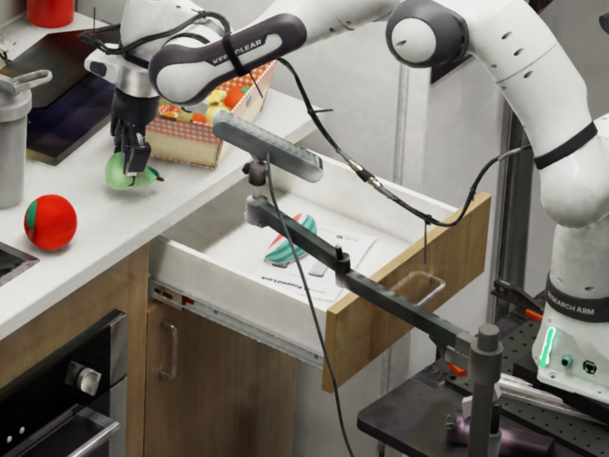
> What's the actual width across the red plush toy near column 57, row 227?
About 0.08 meters, judging by the image.
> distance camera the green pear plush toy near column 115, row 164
4.46 meters from the camera.
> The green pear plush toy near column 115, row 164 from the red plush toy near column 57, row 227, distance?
It's about 0.20 meters.
